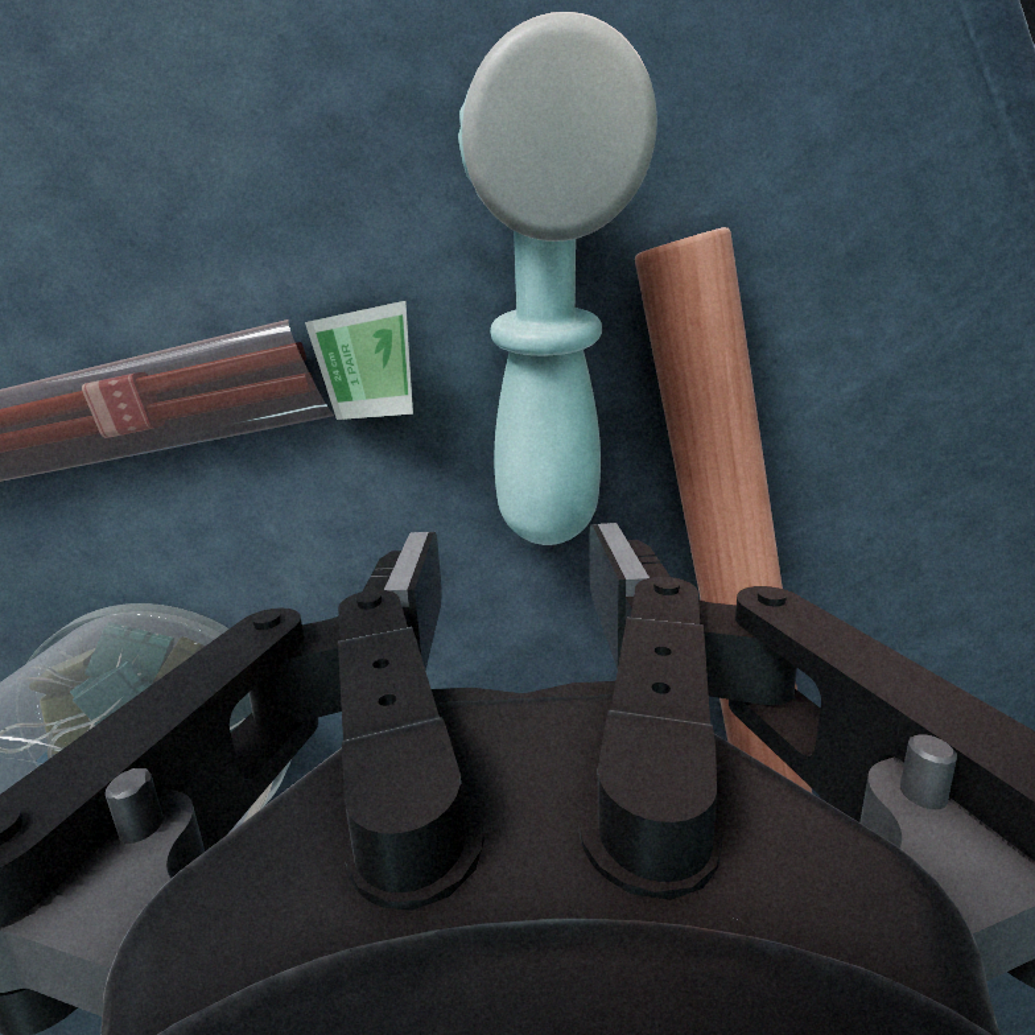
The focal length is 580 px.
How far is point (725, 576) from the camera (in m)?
0.176
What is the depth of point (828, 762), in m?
0.092
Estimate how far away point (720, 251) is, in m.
0.148
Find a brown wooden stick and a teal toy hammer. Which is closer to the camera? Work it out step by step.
Brown wooden stick: at (721, 491), depth ~ 16.7 cm
Teal toy hammer: at (527, 155), depth ~ 9.9 cm
Comparison: 9.9 < 16.7
Closer to the camera: teal toy hammer
